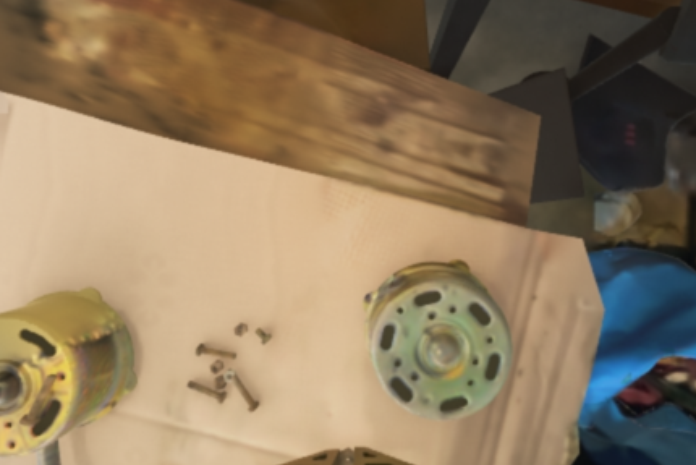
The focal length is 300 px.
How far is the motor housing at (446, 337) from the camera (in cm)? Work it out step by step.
Real span ≈ 7.4 cm
Edge pixels: (372, 362), (506, 318)
Apparent span = sqrt((506 - 372)^2 + (362 - 318)^2) = 141 px
Depth = focal length * real span / apparent span = 300 * 7.4 / 141 = 15.7 cm
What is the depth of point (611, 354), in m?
0.490
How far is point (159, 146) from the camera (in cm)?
19.1
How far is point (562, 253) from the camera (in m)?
0.190
